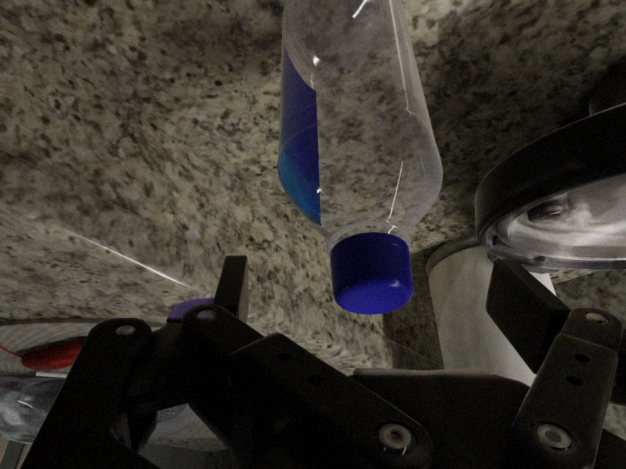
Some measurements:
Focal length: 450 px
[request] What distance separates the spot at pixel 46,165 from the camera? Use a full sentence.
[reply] The z-distance from the camera to the spot at pixel 46,165 is 248 mm.
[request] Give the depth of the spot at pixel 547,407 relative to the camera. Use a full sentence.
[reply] Looking through the camera, the spot at pixel 547,407 is about 79 mm away.
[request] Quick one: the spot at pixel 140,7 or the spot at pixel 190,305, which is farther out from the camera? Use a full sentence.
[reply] In this photo, of the spot at pixel 190,305 and the spot at pixel 140,7, the more distant one is the spot at pixel 140,7.
